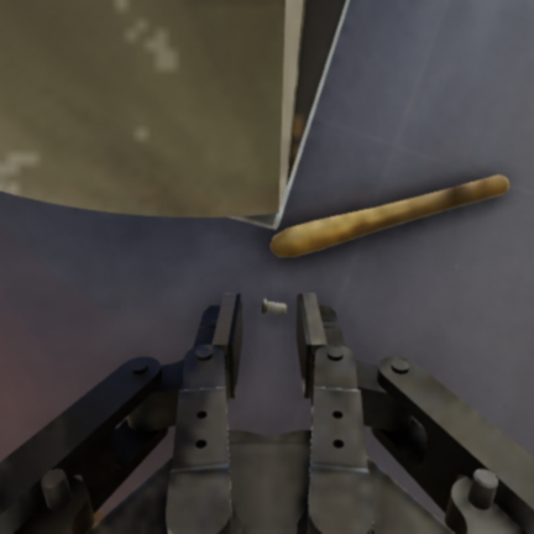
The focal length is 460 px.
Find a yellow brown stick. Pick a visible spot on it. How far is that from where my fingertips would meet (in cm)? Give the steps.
Where the fingertips would meet: pixel (269, 322), depth ≈ 17.9 cm
Yellow brown stick: pixel (388, 214), depth ≈ 20.3 cm
Forward = object depth - fingertip depth = 20.3 - 17.9 = 2.4 cm
Right of the fingertips ≈ 5.3 cm
Down from the fingertips ≈ -4.5 cm
Straight-line distance = sqrt(forward^2 + right^2 + down^2) = sqrt(2.4^2 + 5.3^2 + (-4.5)^2) = 7.4 cm
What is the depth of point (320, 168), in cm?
21.9
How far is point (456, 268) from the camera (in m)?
0.210
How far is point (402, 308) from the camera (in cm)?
20.7
